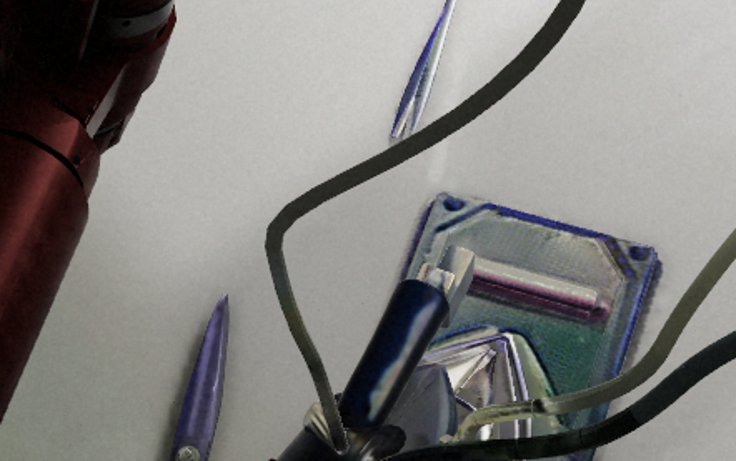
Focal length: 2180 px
1. Based on this photo, what's the distance between the metal tweezers at (x=415, y=100) and the hanging cord at (x=382, y=160)? Use meters. No need to be exact.
approximately 0.6 metres
2. Can you see whether point (x=258, y=458) or the hanging cord at (x=382, y=160) is farther from the camera?
point (x=258, y=458)
3. Check whether the metal tweezers at (x=415, y=100) lies at a greater depth than point (x=9, y=320). (Y/N)
Y
4. From the camera's viewpoint, is point (x=213, y=180) closer in than point (x=335, y=425)? (Y/N)
N
5. Where along the depth axis is point (x=74, y=445), counting from the camera? Use meters. No need to be exact.
approximately 1.4 metres
6. Report the point-to-point distance between point (x=74, y=445) and point (x=213, y=180). Use meters. No need to be exact.
approximately 0.2 metres
